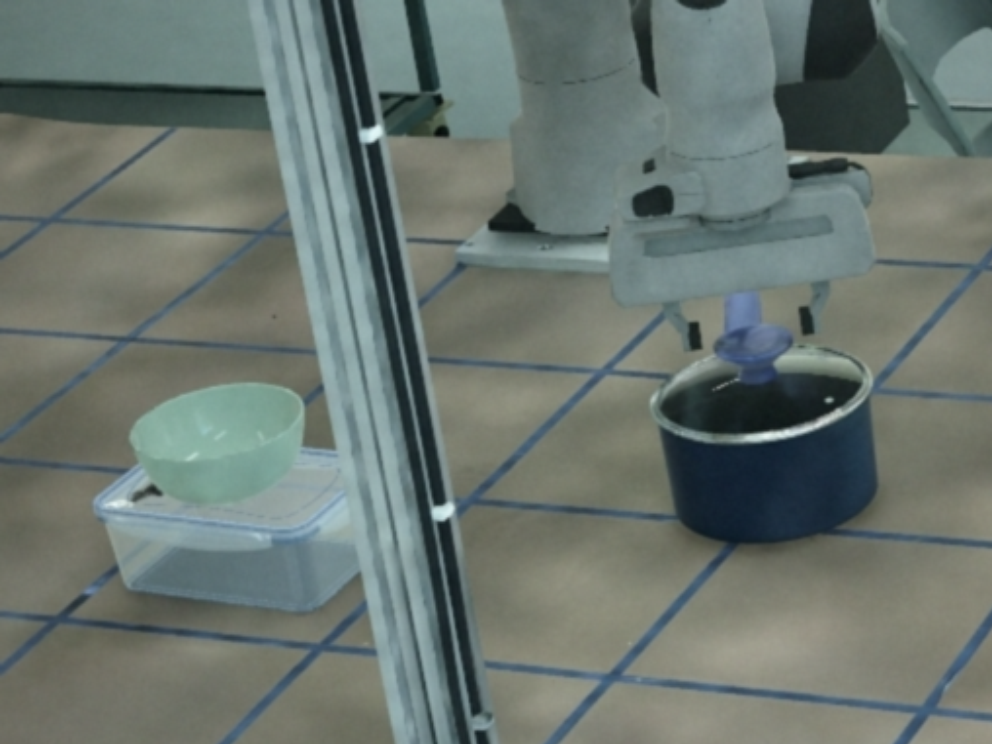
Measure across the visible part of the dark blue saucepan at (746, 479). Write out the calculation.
Actual size ≈ 15.9 cm
Edge pixels: (670, 490), (876, 461)
Size in the image = √((876 - 670)² + (490 - 461)²) = 208 px
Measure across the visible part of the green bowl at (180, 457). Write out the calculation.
Actual size ≈ 12.7 cm
Edge pixels: (138, 462), (304, 429)
Size in the image = √((304 - 138)² + (462 - 429)²) = 169 px
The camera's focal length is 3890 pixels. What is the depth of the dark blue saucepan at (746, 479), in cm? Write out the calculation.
Distance from the camera = focal length · actual size / size in the image = 3890 · 15.9 / 208 = 297.4 cm
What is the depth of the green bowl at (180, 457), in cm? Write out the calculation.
Distance from the camera = focal length · actual size / size in the image = 3890 · 12.7 / 169 = 292.3 cm
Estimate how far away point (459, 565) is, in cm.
250.2
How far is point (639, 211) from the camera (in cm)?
287.4
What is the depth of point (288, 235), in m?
3.653
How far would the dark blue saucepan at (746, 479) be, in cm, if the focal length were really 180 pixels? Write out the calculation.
Distance from the camera = focal length · actual size / size in the image = 180 · 15.9 / 208 = 13.8 cm
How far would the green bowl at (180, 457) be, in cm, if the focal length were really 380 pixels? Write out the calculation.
Distance from the camera = focal length · actual size / size in the image = 380 · 12.7 / 169 = 28.6 cm
